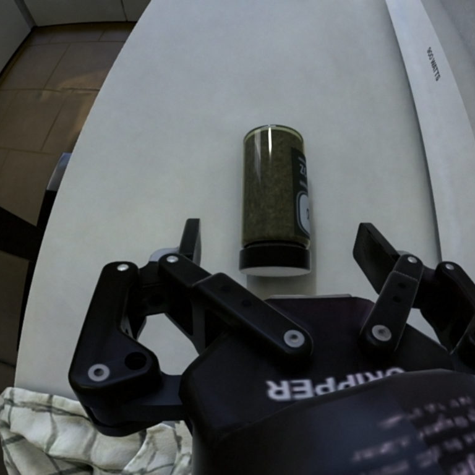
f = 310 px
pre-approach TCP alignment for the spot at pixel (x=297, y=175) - 1 centimeter right and 2 centimeters up
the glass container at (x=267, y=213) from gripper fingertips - 1 centimeter
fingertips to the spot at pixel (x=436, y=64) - 21 centimeters
